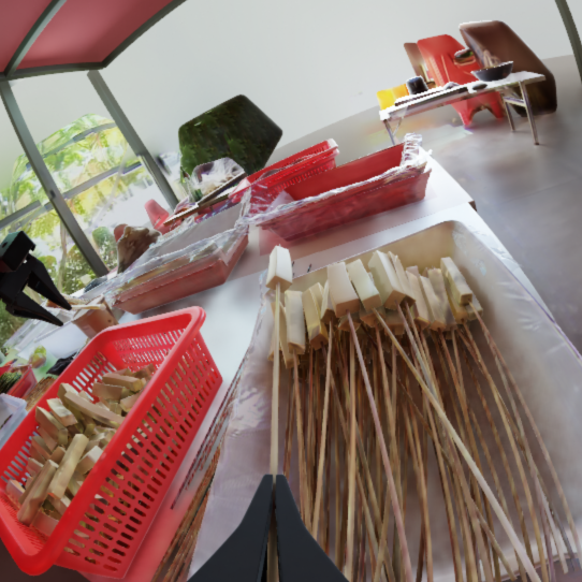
Input: Which of the loaded skewer at (297,337) and the red plastic basket at (186,318) sits nearer to my fingertips?
Output: It's the loaded skewer.
